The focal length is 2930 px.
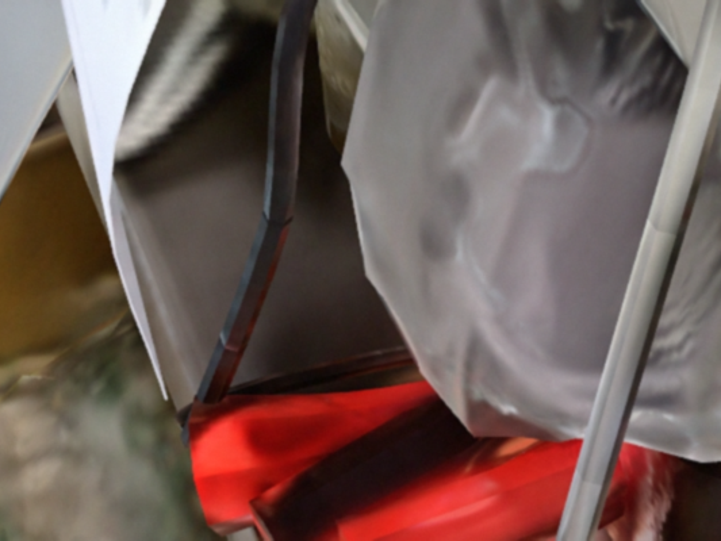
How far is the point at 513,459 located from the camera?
1.518 ft

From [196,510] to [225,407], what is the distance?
0.287 metres

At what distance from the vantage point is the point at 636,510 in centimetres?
46.1

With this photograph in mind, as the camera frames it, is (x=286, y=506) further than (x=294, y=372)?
No

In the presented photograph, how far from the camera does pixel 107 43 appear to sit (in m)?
0.333

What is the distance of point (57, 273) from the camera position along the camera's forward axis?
0.763 metres

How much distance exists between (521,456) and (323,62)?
0.295 ft

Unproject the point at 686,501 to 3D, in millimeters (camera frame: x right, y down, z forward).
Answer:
(49, 35, 440)

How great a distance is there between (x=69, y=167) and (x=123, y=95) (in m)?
0.416

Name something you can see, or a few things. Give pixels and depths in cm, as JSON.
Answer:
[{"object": "black cable", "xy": [253, 288], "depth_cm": 44.1}, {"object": "long thin grey strip", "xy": [603, 419], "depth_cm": 34.2}]

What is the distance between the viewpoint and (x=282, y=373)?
486 millimetres

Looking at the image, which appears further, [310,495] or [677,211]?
[310,495]

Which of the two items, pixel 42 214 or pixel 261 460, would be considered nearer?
pixel 261 460

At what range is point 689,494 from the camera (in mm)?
438

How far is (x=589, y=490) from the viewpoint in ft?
1.143

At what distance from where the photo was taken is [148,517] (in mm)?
758

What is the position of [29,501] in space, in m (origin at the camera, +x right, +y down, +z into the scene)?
(-0.088, 0.061, 0.775)

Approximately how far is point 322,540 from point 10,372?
13.27 inches
